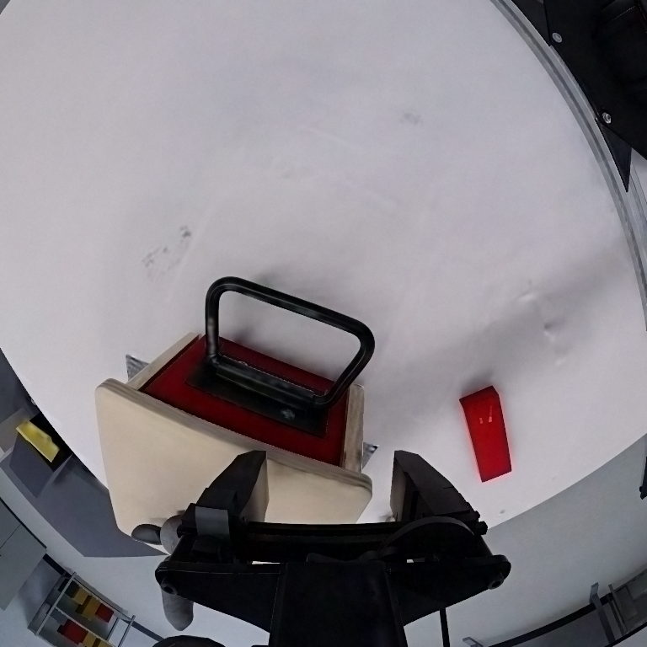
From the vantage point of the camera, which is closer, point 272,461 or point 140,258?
point 272,461

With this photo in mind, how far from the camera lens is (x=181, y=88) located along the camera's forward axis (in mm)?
179

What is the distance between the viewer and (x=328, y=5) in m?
0.150

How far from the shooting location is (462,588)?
0.065 m

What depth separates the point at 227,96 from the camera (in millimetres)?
180

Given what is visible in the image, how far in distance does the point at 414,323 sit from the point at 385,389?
0.055m

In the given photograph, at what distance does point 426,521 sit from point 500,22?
0.291m

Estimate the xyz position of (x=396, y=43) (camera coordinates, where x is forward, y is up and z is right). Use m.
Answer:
(0.157, 0.184, 0.048)

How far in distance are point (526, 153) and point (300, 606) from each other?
256mm

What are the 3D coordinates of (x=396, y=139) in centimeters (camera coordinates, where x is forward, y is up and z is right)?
(18.1, 11.6, 4.6)

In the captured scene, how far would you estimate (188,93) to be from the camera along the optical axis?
180 millimetres

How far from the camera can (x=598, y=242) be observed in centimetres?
18.3

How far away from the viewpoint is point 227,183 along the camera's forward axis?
7.89 inches

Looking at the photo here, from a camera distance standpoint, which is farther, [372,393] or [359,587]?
[372,393]

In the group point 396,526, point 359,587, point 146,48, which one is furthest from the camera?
point 146,48

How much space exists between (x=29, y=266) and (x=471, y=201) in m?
0.400

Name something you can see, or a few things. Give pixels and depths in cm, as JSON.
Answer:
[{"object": "drawer", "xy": [285, 409], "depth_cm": 18.2}, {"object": "red block", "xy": [478, 421], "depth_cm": 22.4}]

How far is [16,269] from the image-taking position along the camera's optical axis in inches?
9.48
